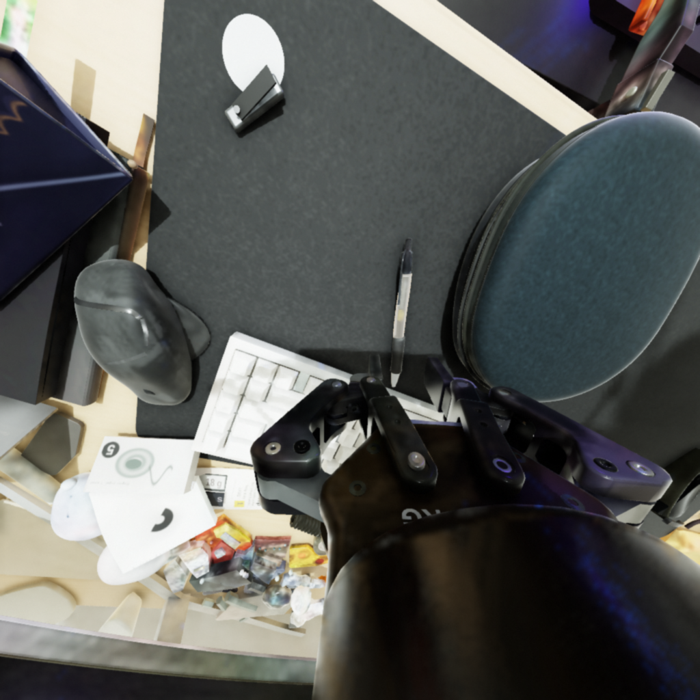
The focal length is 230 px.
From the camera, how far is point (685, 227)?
~151 mm
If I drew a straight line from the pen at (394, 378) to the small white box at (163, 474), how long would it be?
~246 mm
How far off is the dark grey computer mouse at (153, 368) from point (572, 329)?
~312 mm
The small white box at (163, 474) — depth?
~221 mm
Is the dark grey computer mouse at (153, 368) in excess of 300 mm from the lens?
no
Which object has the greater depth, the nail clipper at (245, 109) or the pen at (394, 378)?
the pen
